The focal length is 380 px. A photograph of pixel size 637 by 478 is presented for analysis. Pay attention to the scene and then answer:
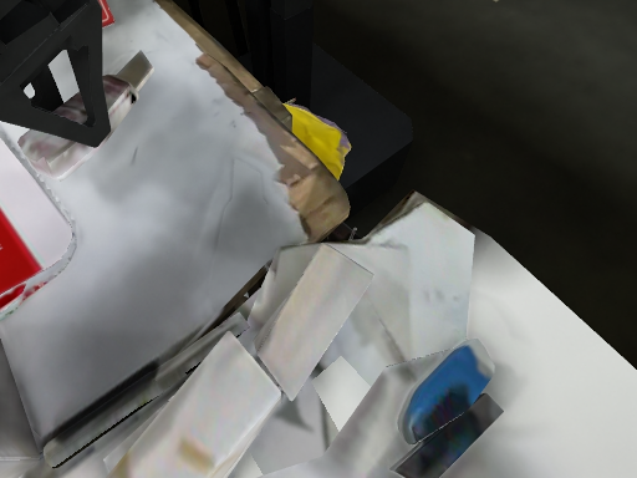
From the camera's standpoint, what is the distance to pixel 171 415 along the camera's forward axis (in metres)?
0.149

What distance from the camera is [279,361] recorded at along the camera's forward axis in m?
0.166

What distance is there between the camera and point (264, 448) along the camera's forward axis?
0.601 ft

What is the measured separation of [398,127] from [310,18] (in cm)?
42.7

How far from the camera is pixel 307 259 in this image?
0.231m

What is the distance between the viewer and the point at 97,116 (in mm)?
204

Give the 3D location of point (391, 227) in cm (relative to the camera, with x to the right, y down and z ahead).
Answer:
(4.7, -0.8, 24.4)

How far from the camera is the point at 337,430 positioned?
188mm

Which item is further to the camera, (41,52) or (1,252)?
(1,252)

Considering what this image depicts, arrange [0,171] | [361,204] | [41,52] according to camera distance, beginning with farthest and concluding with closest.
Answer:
[361,204] → [0,171] → [41,52]

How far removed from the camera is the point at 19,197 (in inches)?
9.29

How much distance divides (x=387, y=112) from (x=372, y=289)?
1.039m

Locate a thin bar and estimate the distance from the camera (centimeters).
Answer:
(134, 397), 18.8 centimeters

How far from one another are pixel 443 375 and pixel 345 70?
122.1 cm

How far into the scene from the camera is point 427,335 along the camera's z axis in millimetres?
213

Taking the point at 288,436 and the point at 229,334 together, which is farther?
the point at 288,436

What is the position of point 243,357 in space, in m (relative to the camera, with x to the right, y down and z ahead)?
(-0.032, 0.050, 0.161)

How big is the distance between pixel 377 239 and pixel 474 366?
91 millimetres
